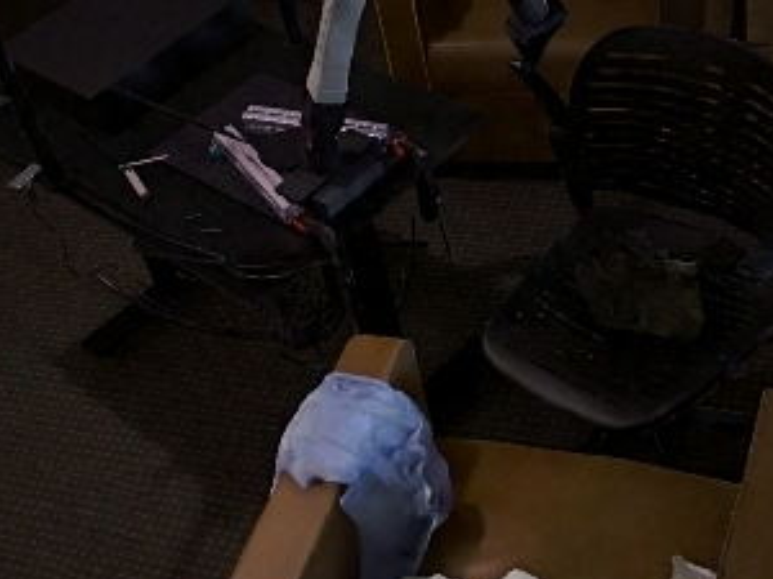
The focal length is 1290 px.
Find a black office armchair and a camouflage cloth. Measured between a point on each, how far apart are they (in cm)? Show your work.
Black office armchair: at (722, 356), depth: about 222.5 cm
Camouflage cloth: at (629, 289), depth: about 231.5 cm
Difference in the image plane: about 18.8 cm
Depth difference = 231.5 - 222.5 = 9.0 cm
Straight-line distance = sqrt(difference in the image plane^2 + depth difference^2) = sqrt(18.8^2 + 9.0^2) = 20.8 cm
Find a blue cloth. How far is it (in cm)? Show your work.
Pixel: (382, 490)
Opposite edges: (306, 398), (422, 554)
Span in pixels = sqrt((422 - 306)^2 + (554 - 398)^2) = 194 px
Physical span: about 30.5 cm
Depth = focal length * physical span / span in pixels = 1290 * 30.5 / 194 = 202.8 cm
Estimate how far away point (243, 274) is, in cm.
222.4
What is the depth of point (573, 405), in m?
2.231
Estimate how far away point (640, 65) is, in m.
2.265
